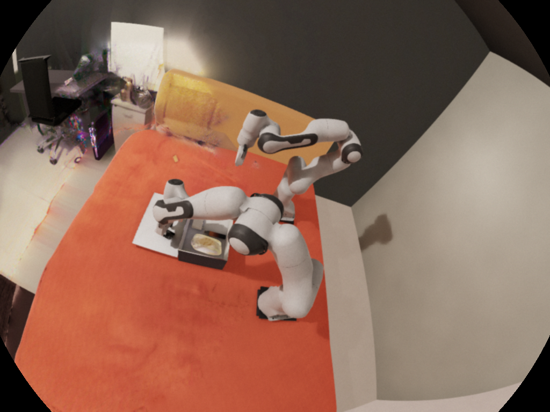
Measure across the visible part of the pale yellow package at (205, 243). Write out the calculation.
Actual size ≈ 16.0 cm
Endpoints: (191, 239), (221, 249)
Size in the image = sqrt((221 - 191)^2 + (249 - 239)^2) = 32 px
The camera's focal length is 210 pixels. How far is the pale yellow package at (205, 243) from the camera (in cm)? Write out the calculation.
Distance = focal length * actual size / size in the image = 210 * 16.0 / 32 = 105.0 cm
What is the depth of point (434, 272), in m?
1.27
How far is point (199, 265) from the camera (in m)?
0.98
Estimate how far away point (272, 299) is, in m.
0.86
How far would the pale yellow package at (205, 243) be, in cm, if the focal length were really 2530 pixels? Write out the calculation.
Distance = focal length * actual size / size in the image = 2530 * 16.0 / 32 = 1265.0 cm
